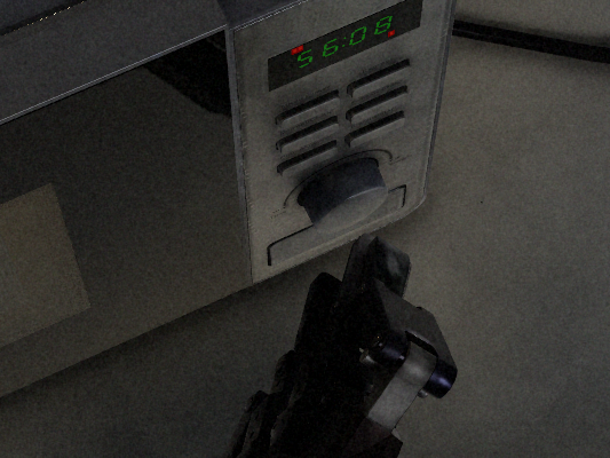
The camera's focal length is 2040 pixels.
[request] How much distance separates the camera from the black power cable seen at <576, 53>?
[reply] 87.5 cm
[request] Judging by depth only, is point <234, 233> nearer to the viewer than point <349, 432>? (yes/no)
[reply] no
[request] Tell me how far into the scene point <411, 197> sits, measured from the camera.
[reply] 82.2 cm
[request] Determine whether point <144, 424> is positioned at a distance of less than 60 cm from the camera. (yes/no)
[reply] no
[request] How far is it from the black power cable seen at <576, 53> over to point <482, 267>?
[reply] 10.4 cm
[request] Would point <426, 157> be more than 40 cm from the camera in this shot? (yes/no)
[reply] yes
